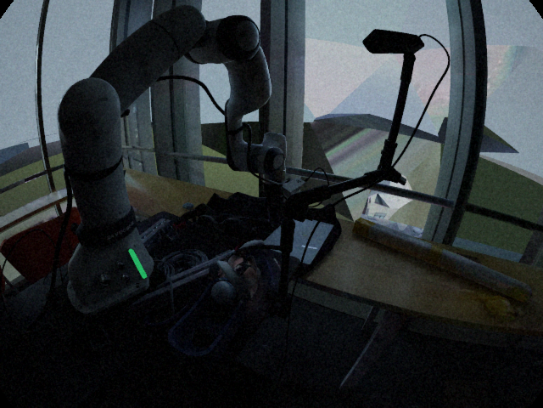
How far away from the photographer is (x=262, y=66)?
19.57 inches

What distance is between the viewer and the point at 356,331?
1.172 meters

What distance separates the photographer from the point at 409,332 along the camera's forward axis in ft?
3.586

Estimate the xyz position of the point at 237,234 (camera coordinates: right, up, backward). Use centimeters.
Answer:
(-13.0, -11.4, -84.7)

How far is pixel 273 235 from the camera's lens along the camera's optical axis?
2.806 feet

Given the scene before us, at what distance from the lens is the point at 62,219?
0.941 metres

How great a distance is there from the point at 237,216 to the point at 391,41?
88.0 centimetres

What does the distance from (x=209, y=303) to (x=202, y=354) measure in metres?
0.144

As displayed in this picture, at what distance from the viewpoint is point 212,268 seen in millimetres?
448

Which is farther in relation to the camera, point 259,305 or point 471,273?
point 471,273

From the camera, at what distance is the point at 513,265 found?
587mm

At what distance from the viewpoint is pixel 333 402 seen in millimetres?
770

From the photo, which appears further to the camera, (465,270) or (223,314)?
(465,270)

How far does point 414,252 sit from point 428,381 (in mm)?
856

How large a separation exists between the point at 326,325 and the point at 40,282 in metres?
1.423

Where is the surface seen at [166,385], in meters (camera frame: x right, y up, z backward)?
(-0.174, -0.301, -0.262)

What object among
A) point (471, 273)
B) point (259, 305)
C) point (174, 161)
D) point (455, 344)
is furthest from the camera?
point (174, 161)
